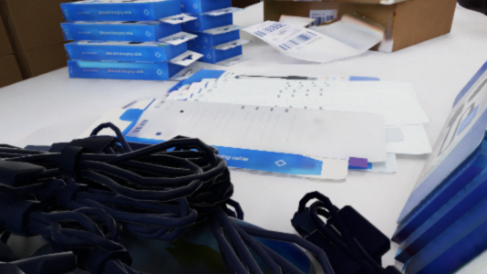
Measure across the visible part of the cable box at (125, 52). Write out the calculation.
Real size ≈ 18.3 cm
Endpoints: (65, 52), (201, 54)
Size in the image = sqrt((201 - 65)^2 + (54 - 52)^2) = 136 px
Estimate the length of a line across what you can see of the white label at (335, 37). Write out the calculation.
Real size ≈ 18.0 cm
Endpoints: (262, 39), (382, 36)
Size in the image = sqrt((382 - 262)^2 + (39 - 36)^2) = 120 px
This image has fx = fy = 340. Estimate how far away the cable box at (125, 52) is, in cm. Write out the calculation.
Depth = focal length * real size / size in the image = 340 * 18.3 / 136 = 45.8 cm
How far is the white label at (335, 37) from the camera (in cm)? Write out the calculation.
Depth = focal length * real size / size in the image = 340 * 18.0 / 120 = 51.0 cm
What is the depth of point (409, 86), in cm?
32.5
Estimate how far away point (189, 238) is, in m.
0.150
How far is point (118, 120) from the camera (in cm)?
30.1
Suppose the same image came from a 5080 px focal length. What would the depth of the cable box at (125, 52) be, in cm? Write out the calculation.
Depth = focal length * real size / size in the image = 5080 * 18.3 / 136 = 683.6 cm
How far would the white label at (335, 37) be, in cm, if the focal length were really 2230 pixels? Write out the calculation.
Depth = focal length * real size / size in the image = 2230 * 18.0 / 120 = 334.5 cm
